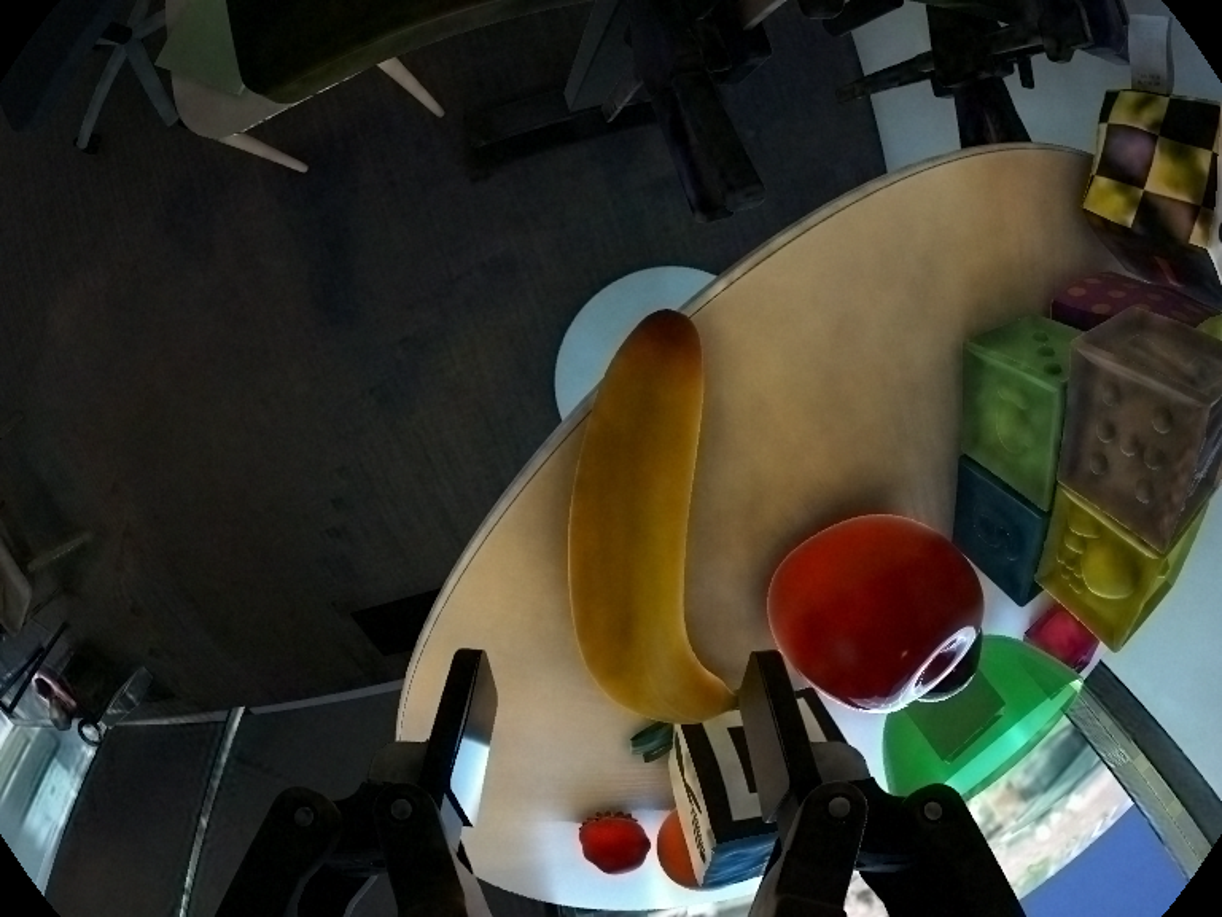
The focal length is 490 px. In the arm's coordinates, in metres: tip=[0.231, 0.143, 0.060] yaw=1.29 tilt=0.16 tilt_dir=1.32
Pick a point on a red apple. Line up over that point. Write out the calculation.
Red apple: pixel (860, 612)
Where the gripper would land: (605, 599)
Gap right in the picture ≈ 0.081 m
Gap up in the picture ≈ -0.010 m
Picture right, in the arm's axes = (cos(yaw), sin(yaw)) = (cos(1.29), sin(1.29)) = (0.277, 0.961)
Picture up, in the arm's axes = (-sin(yaw), cos(yaw)) = (-0.961, 0.277)
Move = gap right * picture right + gap up * picture up = 0.081 * (0.277, 0.961) + (-0.010) * (-0.961, 0.277) = (0.032, 0.075) m
Goal = tip + move = (0.231, 0.143) + (0.032, 0.075) = (0.263, 0.218) m
Distance to move = sqrt(0.032^2 + 0.075^2) = 0.082 m
Lined up before the move (within 0.02 m)? 0.082 >= 0.02, so no
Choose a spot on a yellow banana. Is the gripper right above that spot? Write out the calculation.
Yellow banana: pixel (626, 610)
Where the gripper would land: (605, 599)
Gap right in the picture ≈ 0.006 m
Gap up in the picture ≈ -0.002 m
Picture right, in the arm's axes = (cos(yaw), sin(yaw)) = (cos(1.29), sin(1.29)) = (0.277, 0.961)
Picture up, in the arm's axes = (-sin(yaw), cos(yaw)) = (-0.961, 0.277)
Move = gap right * picture right + gap up * picture up = 0.006 * (0.277, 0.961) + (-0.002) * (-0.961, 0.277) = (0.004, 0.005) m
Goal = tip + move = (0.231, 0.143) + (0.004, 0.005) = (0.235, 0.148) m
Distance to move = sqrt(0.004^2 + 0.005^2) = 0.006 m
Lined up (within 0.02 m)? 0.006 < 0.02, so yes
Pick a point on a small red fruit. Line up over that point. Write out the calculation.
Small red fruit: pixel (624, 844)
Where the gripper would land: (605, 599)
Gap right in the picture ≈ 0.011 m
Gap up in the picture ≈ -0.228 m
Picture right, in the arm's axes = (cos(yaw), sin(yaw)) = (cos(1.29), sin(1.29)) = (0.277, 0.961)
Picture up, in the arm's axes = (-sin(yaw), cos(yaw)) = (-0.961, 0.277)
Move = gap right * picture right + gap up * picture up = 0.011 * (0.277, 0.961) + (-0.228) * (-0.961, 0.277) = (0.222, -0.053) m
Goal = tip + move = (0.231, 0.143) + (0.222, -0.053) = (0.453, 0.090) m
Distance to move = sqrt(0.222^2 + (-0.053)^2) = 0.228 m
Lined up before the move (within 0.02 m)? 0.228 >= 0.02, so no
